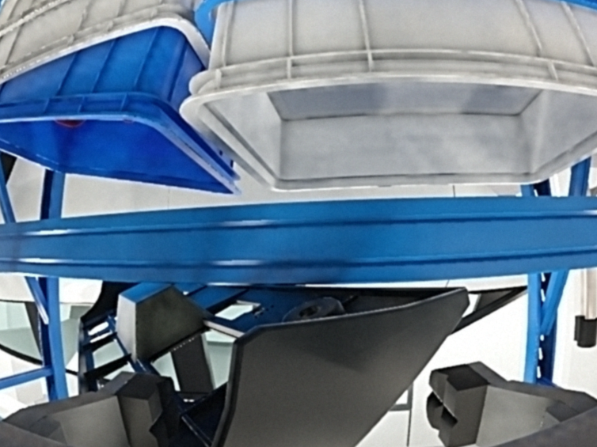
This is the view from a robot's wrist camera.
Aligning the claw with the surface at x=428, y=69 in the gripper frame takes 103 mm right and 172 mm up.
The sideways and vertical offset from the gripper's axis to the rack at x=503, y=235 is 145 mm right and 41 mm up.
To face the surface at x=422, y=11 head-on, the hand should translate 113 mm right and 244 mm up.
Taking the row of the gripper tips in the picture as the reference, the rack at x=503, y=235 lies above it.
